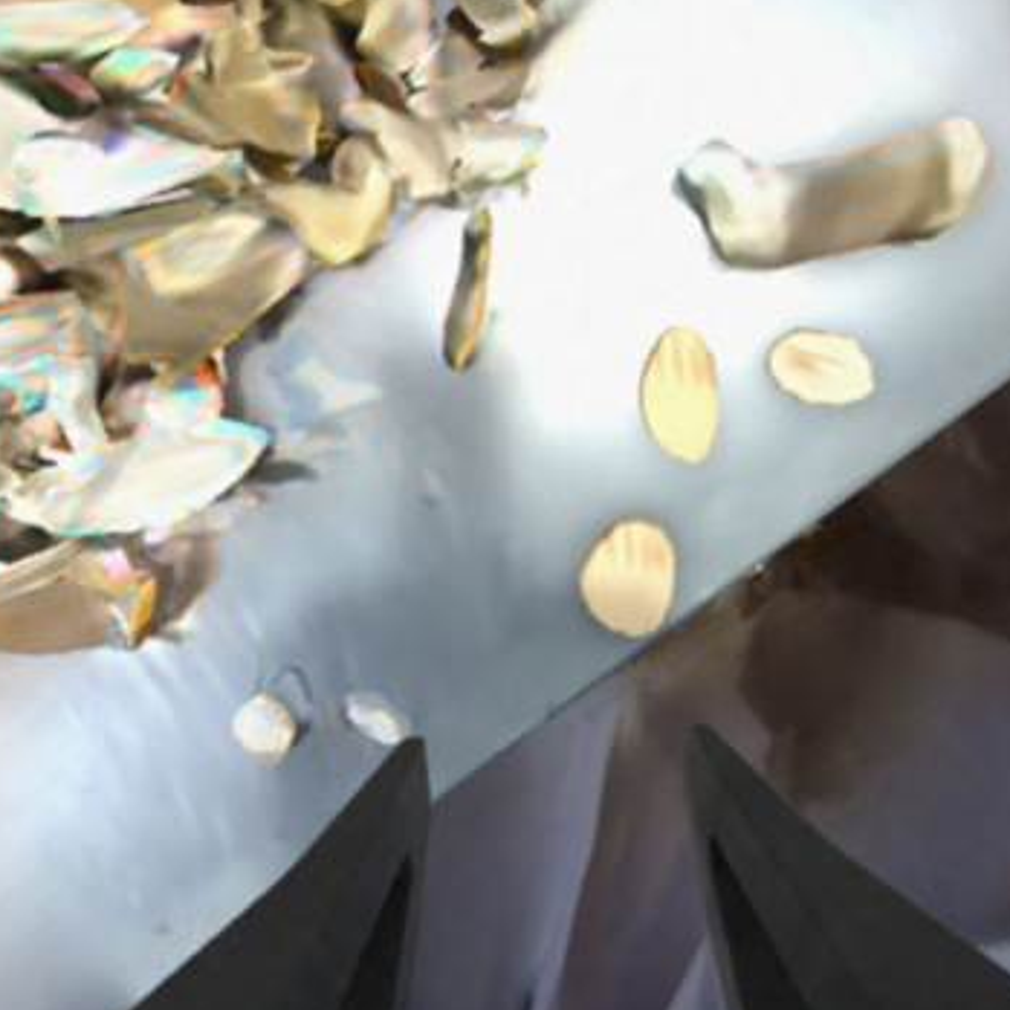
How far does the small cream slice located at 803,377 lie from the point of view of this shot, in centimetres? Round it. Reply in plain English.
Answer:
The range from the camera to the small cream slice located at 803,377 is 16 centimetres.
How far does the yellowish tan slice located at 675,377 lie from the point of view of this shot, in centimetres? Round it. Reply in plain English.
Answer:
The range from the camera to the yellowish tan slice located at 675,377 is 16 centimetres.
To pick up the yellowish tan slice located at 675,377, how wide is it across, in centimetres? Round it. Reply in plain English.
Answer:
The span of the yellowish tan slice located at 675,377 from edge to edge is 2 centimetres.
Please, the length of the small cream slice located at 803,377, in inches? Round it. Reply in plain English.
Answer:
From one end to the other, the small cream slice located at 803,377 is roughly 1 inch.
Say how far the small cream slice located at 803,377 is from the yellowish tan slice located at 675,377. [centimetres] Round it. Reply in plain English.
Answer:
As the crow flies, the small cream slice located at 803,377 to the yellowish tan slice located at 675,377 is 3 centimetres.
